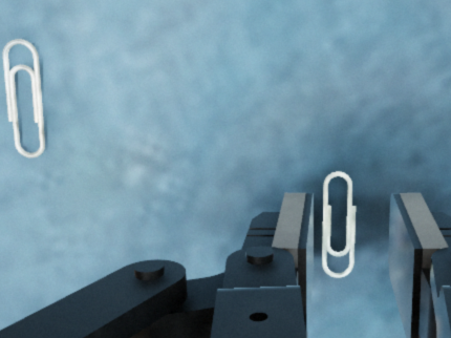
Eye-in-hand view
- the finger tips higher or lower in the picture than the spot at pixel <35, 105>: lower
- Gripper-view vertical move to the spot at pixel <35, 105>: up
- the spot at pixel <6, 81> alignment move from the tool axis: left: 8.2 centimeters / up: 3.6 centimeters
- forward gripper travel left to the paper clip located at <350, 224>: 1.2 centimeters
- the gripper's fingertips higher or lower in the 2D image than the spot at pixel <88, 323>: higher
